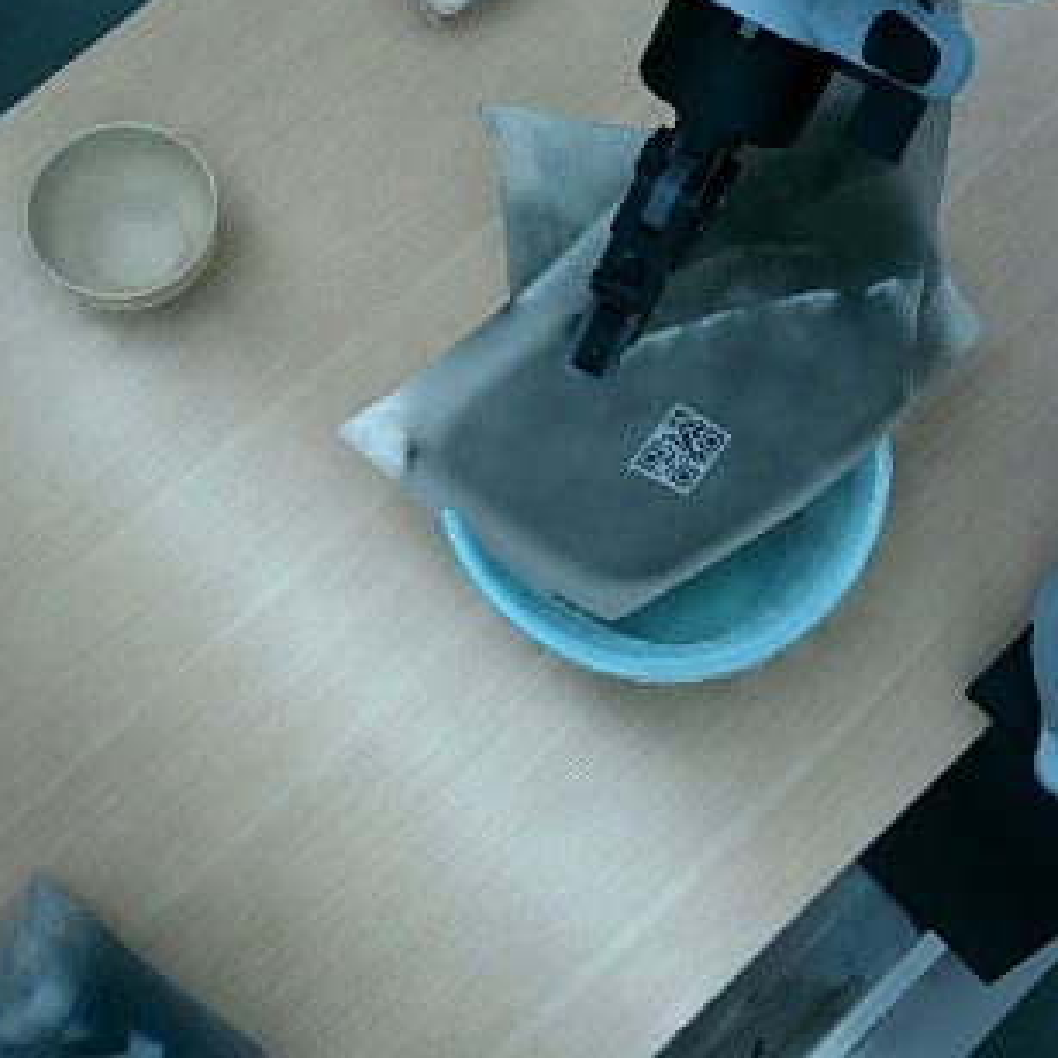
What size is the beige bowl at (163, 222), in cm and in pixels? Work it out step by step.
True span: about 10.1 cm
Opposite edges: (57, 282), (192, 146)
Span in pixels = sqrt((192 - 57)^2 + (282 - 146)^2) = 192 px
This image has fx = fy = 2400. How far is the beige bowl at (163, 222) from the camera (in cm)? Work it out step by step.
Depth = focal length * true span / span in pixels = 2400 * 10.1 / 192 = 126.2 cm
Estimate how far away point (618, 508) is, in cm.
115.7
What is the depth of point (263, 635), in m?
1.222
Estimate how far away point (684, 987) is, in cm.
117.1
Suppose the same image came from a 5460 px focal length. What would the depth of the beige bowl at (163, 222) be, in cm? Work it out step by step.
Depth = focal length * true span / span in pixels = 5460 * 10.1 / 192 = 287.2 cm
